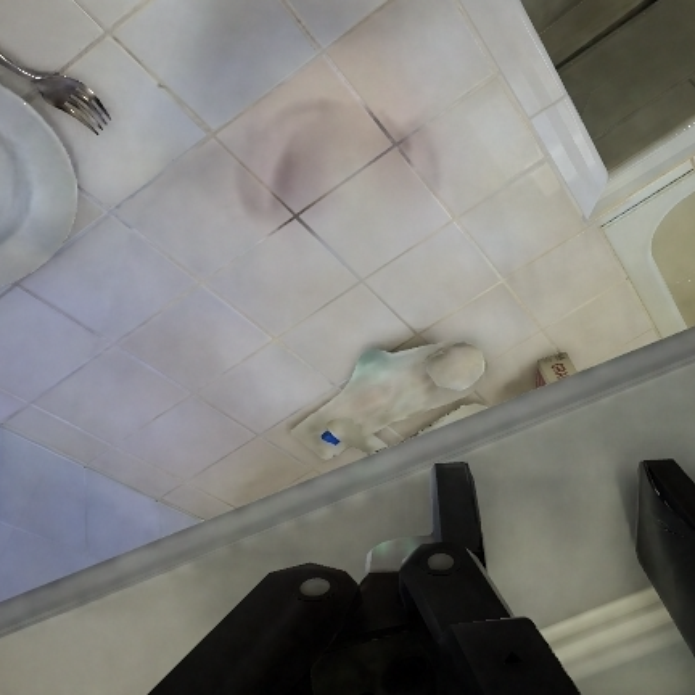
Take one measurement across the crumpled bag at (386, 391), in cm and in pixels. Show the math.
Physical size: about 23.1 cm
Opposite edges: (304, 443), (466, 341)
Apparent size = sqrt((466 - 304)^2 + (443 - 341)^2) = 191 px
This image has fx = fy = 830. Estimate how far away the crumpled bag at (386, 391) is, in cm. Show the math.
Distance = focal length * physical size / apparent size = 830 * 23.1 / 191 = 100.4 cm
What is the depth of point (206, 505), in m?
1.04
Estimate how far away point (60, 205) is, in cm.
64.9
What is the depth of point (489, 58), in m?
0.69
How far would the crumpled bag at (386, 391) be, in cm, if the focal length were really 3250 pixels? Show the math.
Distance = focal length * physical size / apparent size = 3250 * 23.1 / 191 = 393.1 cm
